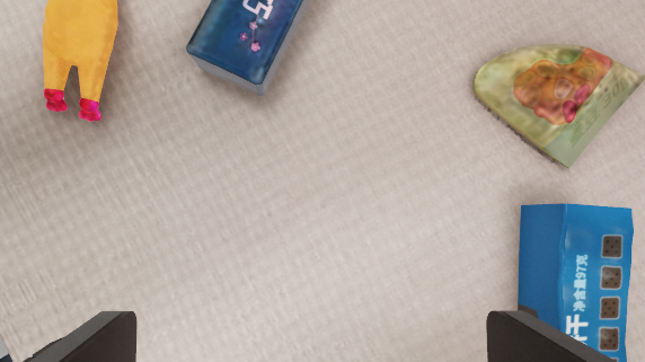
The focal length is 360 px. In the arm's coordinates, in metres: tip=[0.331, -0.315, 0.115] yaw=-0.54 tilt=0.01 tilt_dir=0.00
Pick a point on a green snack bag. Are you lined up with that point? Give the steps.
Green snack bag: at (531, 90)
Going straight down, the gripper lands at: (293, 238)
Error right in the picture ≈ 0.173 m
Error up in the picture ≈ 0.107 m
Picture right, in the arm's axes = (cos(yaw), sin(yaw)) = (cos(-0.54), sin(-0.54)) = (0.858, -0.514)
Picture up, in the arm's axes = (-sin(yaw), cos(yaw)) = (0.514, 0.858)
Move = error right · picture right + error up · picture up = 0.173 · (0.858, -0.514) + 0.107 · (0.514, 0.858) = (0.203, 0.003) m
Goal = tip + move = (0.331, -0.315) + (0.203, 0.003) = (0.534, -0.312) m
Length of the move = √(0.203² + 0.003²) = 0.203 m
Lined up (within 0.02 m)? 0.203 ≥ 0.02, so no
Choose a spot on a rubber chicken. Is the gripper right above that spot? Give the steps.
Rubber chicken: at (89, 9)
Going straight down, the gripper lands at: (293, 238)
Error right in the picture ≈ -0.137 m
Error up in the picture ≈ 0.159 m
Picture right, in the arm's axes = (cos(yaw), sin(yaw)) = (cos(-0.54), sin(-0.54)) = (0.858, -0.514)
Picture up, in the arm's axes = (-sin(yaw), cos(yaw)) = (0.514, 0.858)
Move = error right · picture right + error up · picture up = -0.137 · (0.858, -0.514) + 0.159 · (0.514, 0.858) = (-0.036, 0.207) m
Goal = tip + move = (0.331, -0.315) + (-0.036, 0.207) = (0.295, -0.108) m
Length of the move = √((-0.036)² + 0.207²) = 0.210 m
Lined up (within 0.02 m)? 0.210 ≥ 0.02, so no
